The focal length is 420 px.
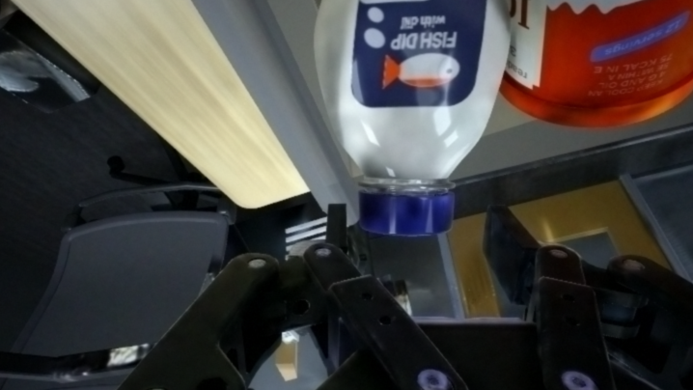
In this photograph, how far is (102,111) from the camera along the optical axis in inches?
62.38

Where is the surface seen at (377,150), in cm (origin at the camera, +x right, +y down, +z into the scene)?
(1.2, -1.7, 16.4)

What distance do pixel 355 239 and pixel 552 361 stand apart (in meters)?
2.00

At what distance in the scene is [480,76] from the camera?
163 millimetres

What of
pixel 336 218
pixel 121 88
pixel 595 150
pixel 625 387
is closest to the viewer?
pixel 625 387

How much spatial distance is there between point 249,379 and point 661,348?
0.11m

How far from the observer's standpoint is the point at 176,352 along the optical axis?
84mm

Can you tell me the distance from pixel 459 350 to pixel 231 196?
326mm

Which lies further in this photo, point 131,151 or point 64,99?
point 131,151

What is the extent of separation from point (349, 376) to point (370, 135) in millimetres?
101

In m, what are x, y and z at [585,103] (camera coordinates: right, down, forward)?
(0.098, -0.037, 0.172)

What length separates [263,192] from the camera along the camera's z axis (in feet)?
1.26

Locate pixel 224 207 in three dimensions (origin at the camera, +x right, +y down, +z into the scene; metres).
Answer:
(-0.389, 0.039, 1.342)

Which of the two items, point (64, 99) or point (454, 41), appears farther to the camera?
point (64, 99)

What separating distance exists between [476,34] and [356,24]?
0.150ft

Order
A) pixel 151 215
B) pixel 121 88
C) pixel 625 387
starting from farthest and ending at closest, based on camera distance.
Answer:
pixel 151 215 → pixel 121 88 → pixel 625 387

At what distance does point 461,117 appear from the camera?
16.2cm

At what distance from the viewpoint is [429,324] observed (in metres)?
0.10

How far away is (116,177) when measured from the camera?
68.00 inches

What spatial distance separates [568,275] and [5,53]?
32.2cm

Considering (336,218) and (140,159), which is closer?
(336,218)

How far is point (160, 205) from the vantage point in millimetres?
1470

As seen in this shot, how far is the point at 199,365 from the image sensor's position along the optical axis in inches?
3.19
